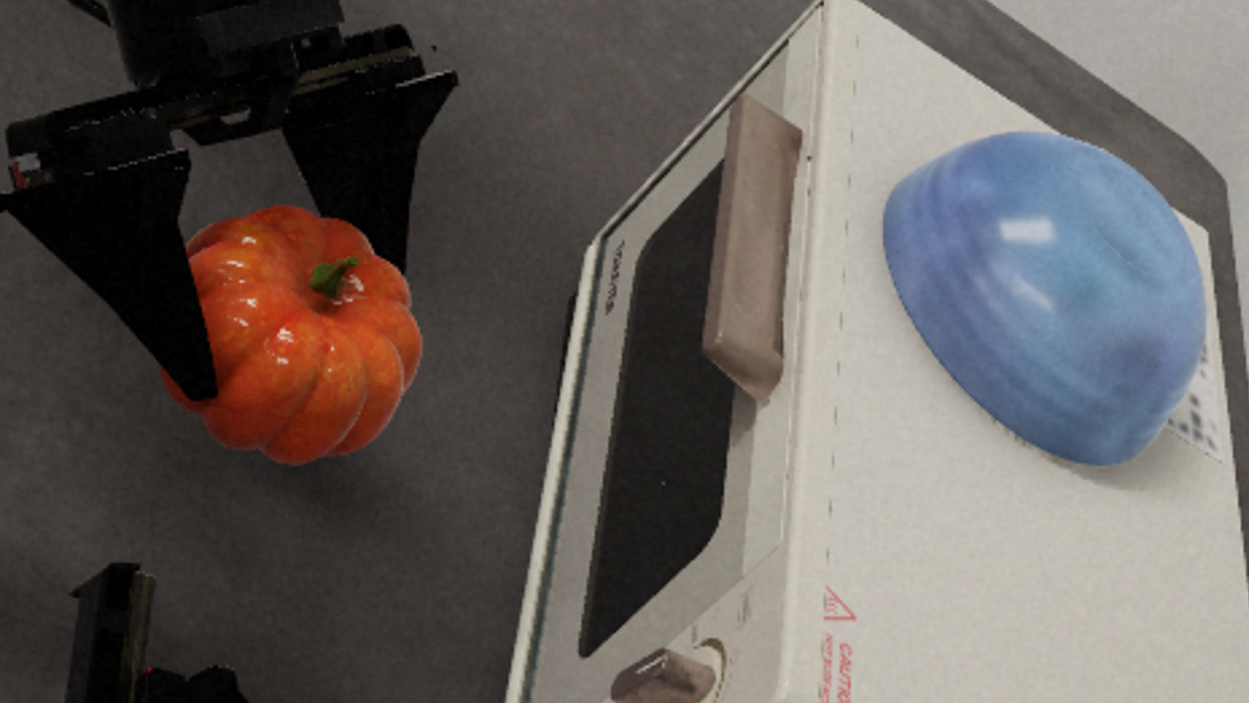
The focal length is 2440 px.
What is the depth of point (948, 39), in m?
1.44
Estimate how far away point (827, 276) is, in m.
0.84
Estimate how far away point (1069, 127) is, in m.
1.47
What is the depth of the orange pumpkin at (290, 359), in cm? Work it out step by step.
Physical span: about 7.7 cm
Edges: (269, 457), (321, 218)
Span in pixels = sqrt((321 - 269)^2 + (457 - 218)^2) = 245 px
Depth = focal length * physical span / span in pixels = 2440 * 7.7 / 245 = 76.7 cm
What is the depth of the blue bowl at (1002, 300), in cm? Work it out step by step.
Physical span: about 12.5 cm
Edges: (930, 159), (1177, 406)
Span in pixels = sqrt((1177 - 930)^2 + (406 - 159)^2) = 349 px
Depth = focal length * physical span / span in pixels = 2440 * 12.5 / 349 = 87.4 cm
